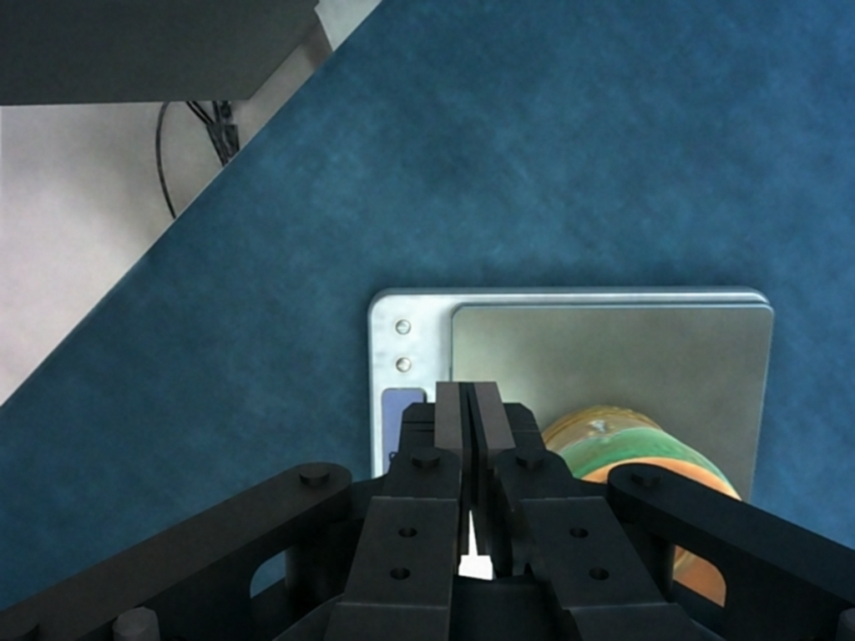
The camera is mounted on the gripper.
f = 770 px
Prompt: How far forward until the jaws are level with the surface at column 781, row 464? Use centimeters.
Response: 8cm

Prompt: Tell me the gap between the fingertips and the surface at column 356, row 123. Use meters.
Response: 0.11m

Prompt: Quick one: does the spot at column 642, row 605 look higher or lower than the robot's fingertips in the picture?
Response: Lower

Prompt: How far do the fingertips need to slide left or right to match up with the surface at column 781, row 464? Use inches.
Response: Right 4in

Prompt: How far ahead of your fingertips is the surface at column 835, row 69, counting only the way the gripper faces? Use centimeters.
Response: 8cm

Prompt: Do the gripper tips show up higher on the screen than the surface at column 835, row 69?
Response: No

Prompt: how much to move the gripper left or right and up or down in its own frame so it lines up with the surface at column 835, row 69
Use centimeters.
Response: Right 11cm and up 8cm

